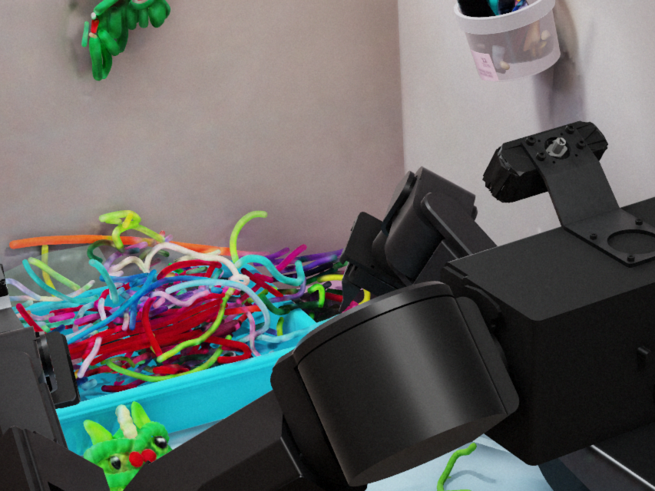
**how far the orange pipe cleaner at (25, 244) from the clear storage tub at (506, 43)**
About 0.58 meters

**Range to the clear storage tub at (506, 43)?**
About 2.47 meters

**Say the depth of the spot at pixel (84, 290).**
About 2.69 meters

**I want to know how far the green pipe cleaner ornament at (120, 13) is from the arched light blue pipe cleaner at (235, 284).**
About 0.30 meters

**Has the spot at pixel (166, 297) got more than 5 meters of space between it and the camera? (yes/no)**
No

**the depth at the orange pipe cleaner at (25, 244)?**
About 2.72 meters

